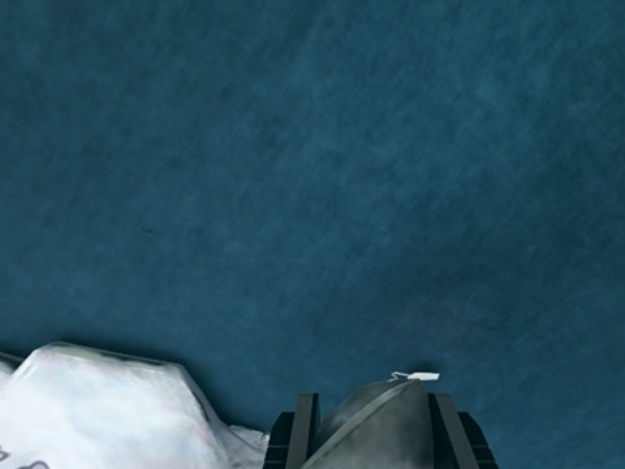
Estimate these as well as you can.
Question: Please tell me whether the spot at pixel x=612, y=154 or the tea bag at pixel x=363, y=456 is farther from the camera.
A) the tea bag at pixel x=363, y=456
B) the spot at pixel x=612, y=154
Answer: B) the spot at pixel x=612, y=154

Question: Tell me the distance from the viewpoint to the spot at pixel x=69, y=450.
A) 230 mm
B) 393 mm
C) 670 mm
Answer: A) 230 mm

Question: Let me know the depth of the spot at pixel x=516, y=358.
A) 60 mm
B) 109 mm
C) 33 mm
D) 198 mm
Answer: D) 198 mm

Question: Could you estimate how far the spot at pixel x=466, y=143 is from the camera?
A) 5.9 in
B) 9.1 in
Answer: A) 5.9 in

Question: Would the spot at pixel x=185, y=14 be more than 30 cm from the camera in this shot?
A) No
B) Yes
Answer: A) No

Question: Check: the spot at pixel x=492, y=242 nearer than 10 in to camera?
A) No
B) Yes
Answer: B) Yes

